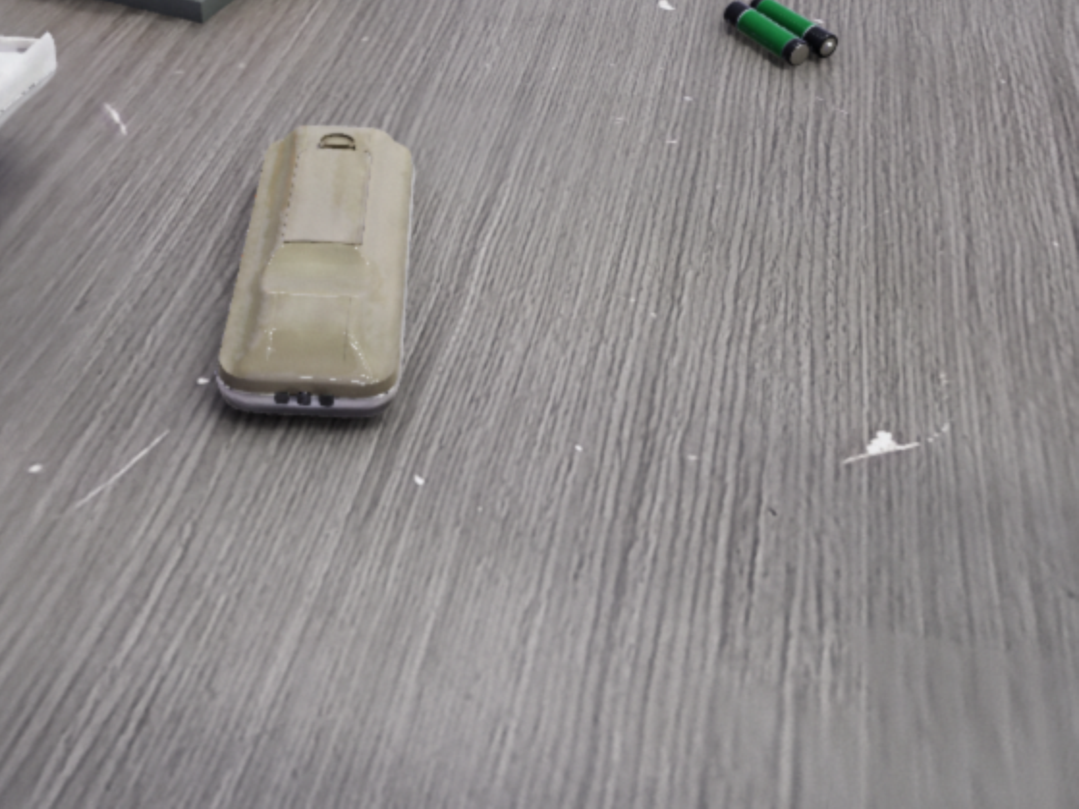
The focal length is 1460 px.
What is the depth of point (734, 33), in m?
0.596
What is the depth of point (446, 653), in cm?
33.9
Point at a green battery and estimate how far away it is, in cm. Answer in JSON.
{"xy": [796, 51], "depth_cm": 56.7}
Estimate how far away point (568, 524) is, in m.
0.372
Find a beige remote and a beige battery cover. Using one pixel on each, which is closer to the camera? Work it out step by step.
Beige remote: pixel (305, 302), depth ≈ 40.9 cm
Beige battery cover: pixel (323, 176), depth ≈ 46.0 cm
Compare the depths: 40.9 < 46.0
Answer: beige remote
